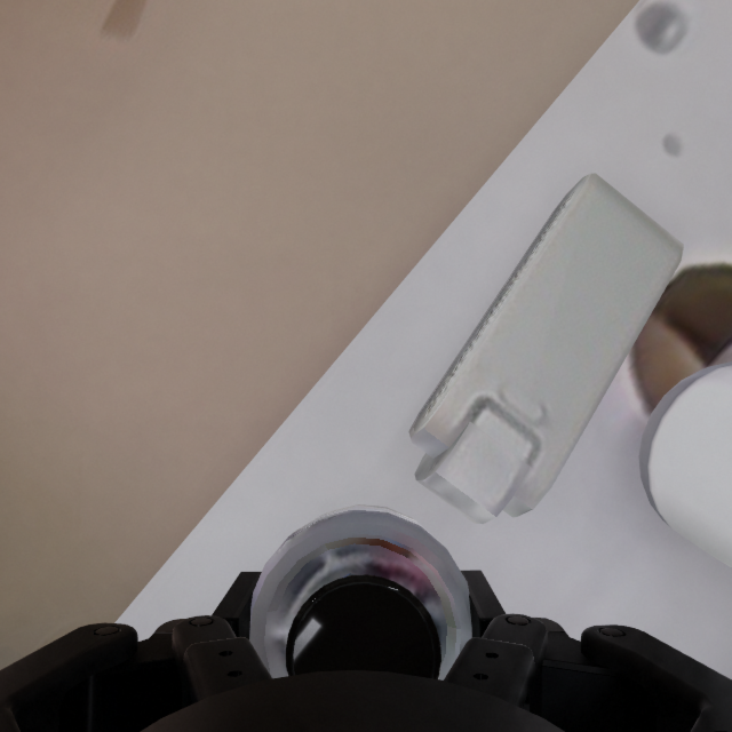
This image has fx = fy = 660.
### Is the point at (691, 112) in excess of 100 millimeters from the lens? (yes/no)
yes

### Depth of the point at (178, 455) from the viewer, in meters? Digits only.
0.262

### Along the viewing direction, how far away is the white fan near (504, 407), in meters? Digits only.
0.175

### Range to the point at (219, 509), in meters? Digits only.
0.221

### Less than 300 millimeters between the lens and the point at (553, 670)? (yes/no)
yes

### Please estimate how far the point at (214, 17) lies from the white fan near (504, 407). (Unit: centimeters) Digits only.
20.3

